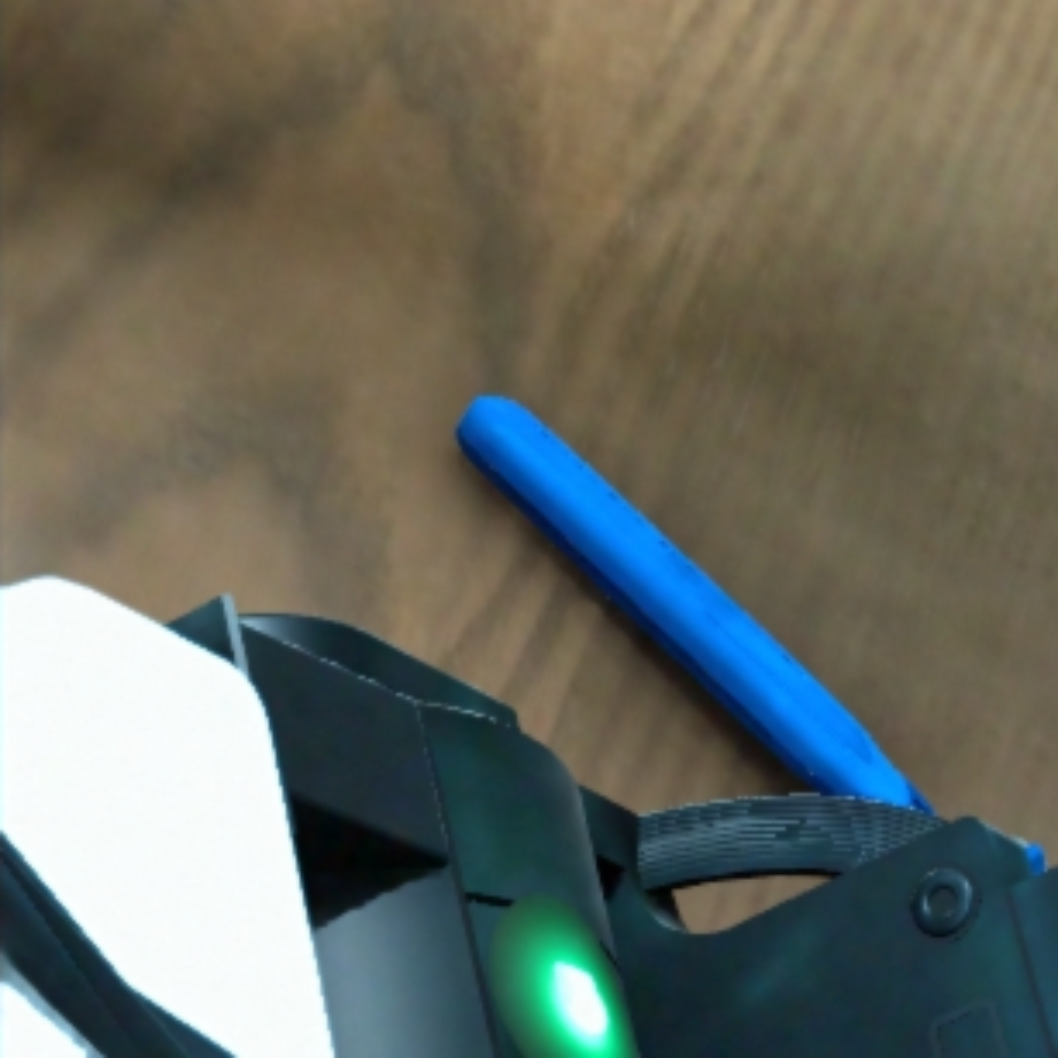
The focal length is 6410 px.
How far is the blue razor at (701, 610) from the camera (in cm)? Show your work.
Actual size ≈ 1.3 cm
Endpoints: (665, 649), (722, 589)
Apparent size = √((722 − 665)² + (649 − 589)²) = 83 px
Distance = focal length × actual size / apparent size = 6410 × 1.3 / 83 = 100.4 cm
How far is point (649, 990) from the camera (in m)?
0.505
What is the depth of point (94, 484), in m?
0.951
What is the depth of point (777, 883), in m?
0.987
